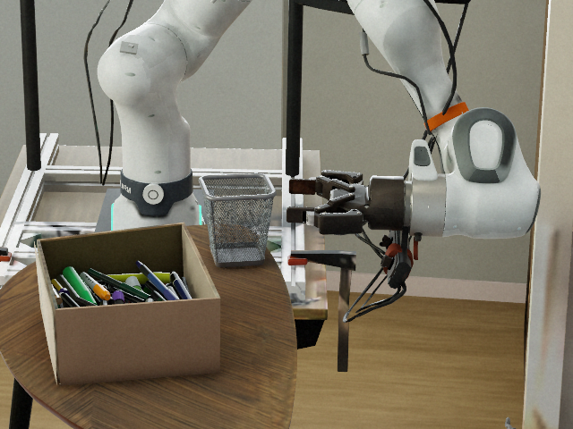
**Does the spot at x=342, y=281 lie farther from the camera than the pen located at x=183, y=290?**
Yes

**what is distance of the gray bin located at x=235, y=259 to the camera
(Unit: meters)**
2.36 m

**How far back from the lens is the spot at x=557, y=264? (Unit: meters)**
3.49 m

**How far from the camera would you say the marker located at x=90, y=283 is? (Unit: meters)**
2.13 m

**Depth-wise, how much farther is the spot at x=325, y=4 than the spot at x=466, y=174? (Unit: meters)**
0.68 m

